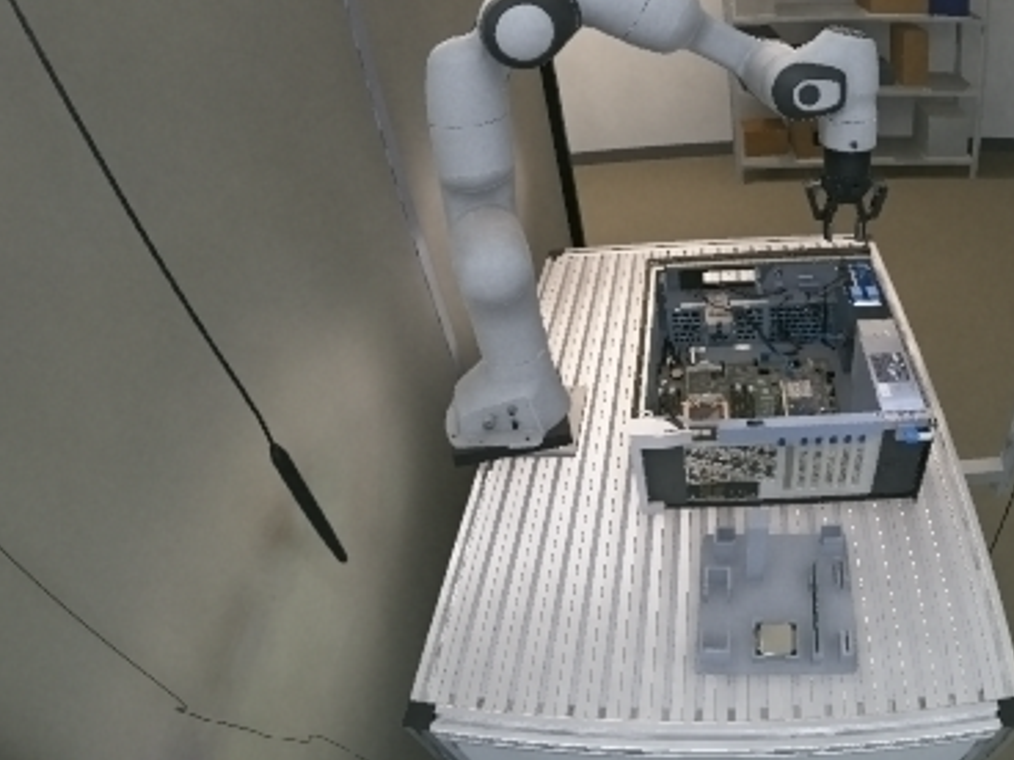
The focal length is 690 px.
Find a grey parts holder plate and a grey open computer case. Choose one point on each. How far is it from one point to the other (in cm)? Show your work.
Grey parts holder plate: pixel (753, 565), depth ~ 86.8 cm
Grey open computer case: pixel (734, 436), depth ~ 90.5 cm
Gap in the image plane ~ 17.3 cm
Depth gap = 90.5 - 86.8 = 3.7 cm
Distance = sqrt(gap in the image plane**2 + depth gap**2) = sqrt(17.3**2 + 3.7**2) = 17.7 cm
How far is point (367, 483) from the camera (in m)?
1.159
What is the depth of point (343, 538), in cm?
105.9
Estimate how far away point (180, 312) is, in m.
0.715
